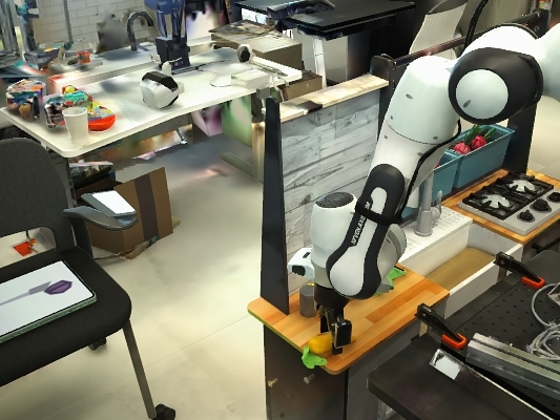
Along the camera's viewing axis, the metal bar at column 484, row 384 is 1.06 m out.
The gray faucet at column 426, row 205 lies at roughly 1.70 m from the camera.
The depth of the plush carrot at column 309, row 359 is 1.33 m.
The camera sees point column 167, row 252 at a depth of 2.72 m.
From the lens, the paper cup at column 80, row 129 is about 2.18 m away.
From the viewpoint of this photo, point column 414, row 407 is 1.04 m away.
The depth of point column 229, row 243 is 2.77 m.
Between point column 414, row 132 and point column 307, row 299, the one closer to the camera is point column 414, row 132.
